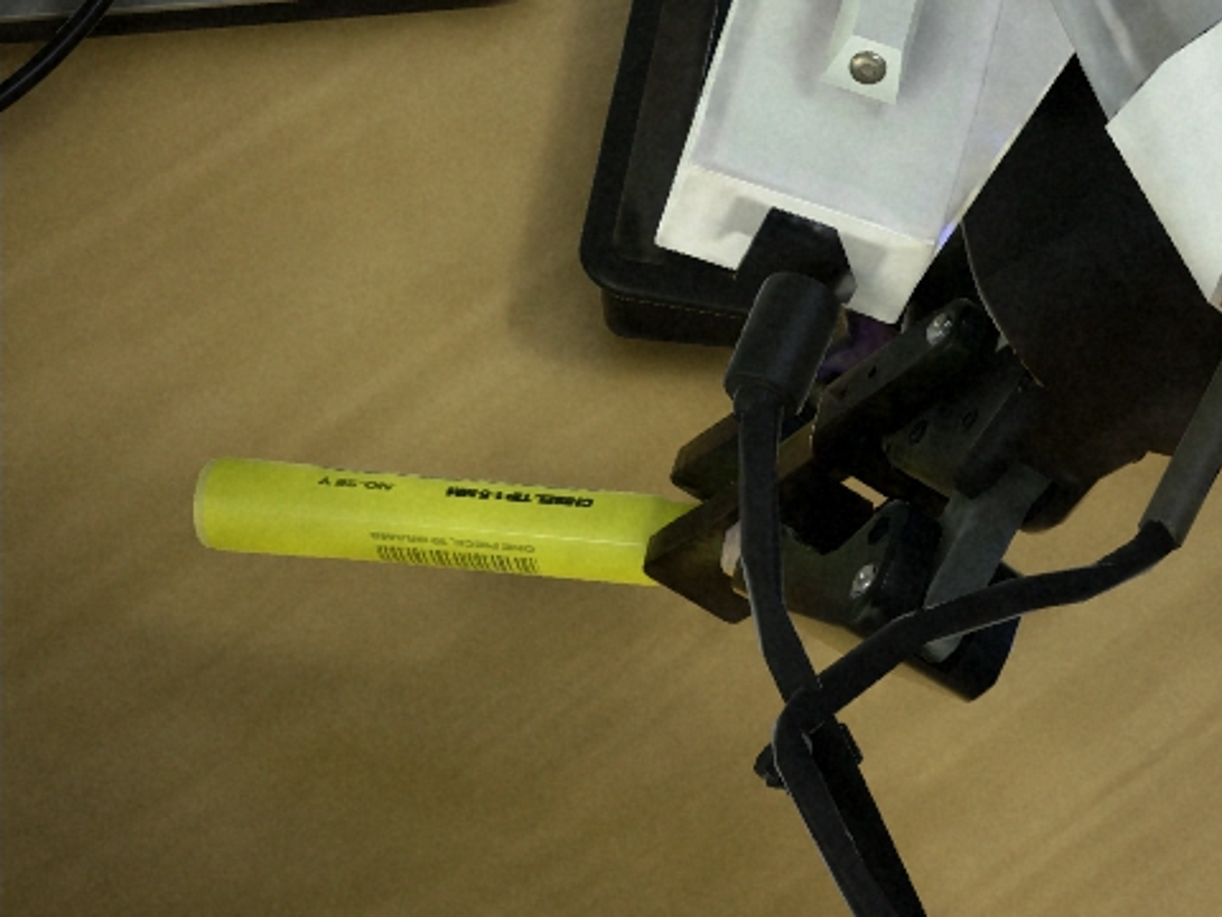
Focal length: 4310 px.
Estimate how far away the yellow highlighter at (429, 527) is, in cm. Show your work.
True size ≈ 1.7 cm
Opposite edges: (426, 565), (434, 476)
Size in the image = √((434 − 426)² + (565 − 476)²) = 89 px
Depth = focal length × true size ÷ size in the image = 4310 × 1.7 ÷ 89 = 82.3 cm
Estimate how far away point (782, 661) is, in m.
0.573
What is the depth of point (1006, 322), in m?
0.677
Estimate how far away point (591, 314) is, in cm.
91.5
